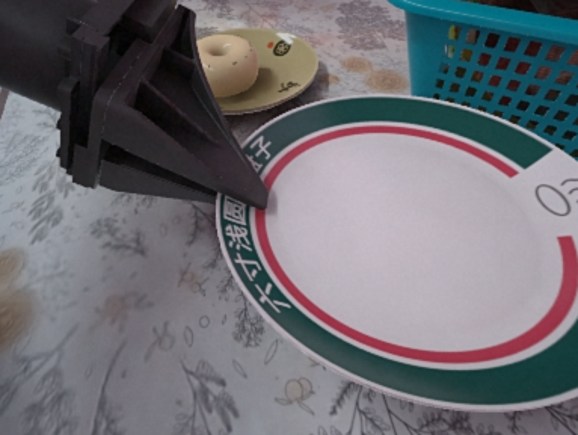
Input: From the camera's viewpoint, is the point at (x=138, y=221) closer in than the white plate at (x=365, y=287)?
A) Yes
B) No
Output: B
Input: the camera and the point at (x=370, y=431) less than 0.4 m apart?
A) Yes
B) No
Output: A
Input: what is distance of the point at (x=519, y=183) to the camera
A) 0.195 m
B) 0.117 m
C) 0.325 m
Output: A
